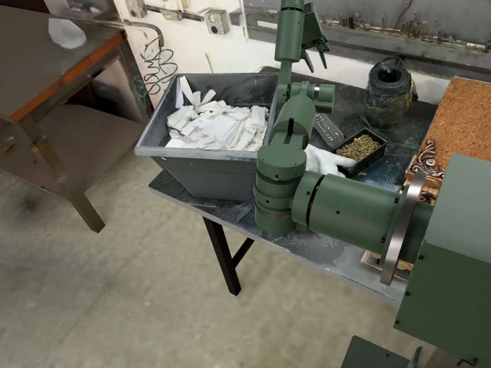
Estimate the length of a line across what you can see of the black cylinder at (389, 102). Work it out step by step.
True span ≈ 25.3 cm
Edges: (385, 130), (398, 56)
Span in pixels = sqrt((398 - 385)^2 + (130 - 56)^2) = 75 px
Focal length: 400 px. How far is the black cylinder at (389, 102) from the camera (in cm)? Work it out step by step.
Depth = focal length * true span / span in pixels = 400 * 25.3 / 75 = 134.9 cm
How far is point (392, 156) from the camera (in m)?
1.342
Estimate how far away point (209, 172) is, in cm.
116.9
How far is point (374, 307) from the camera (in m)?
2.029
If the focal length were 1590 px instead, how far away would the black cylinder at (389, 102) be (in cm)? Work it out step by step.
Depth = focal length * true span / span in pixels = 1590 * 25.3 / 75 = 536.4 cm
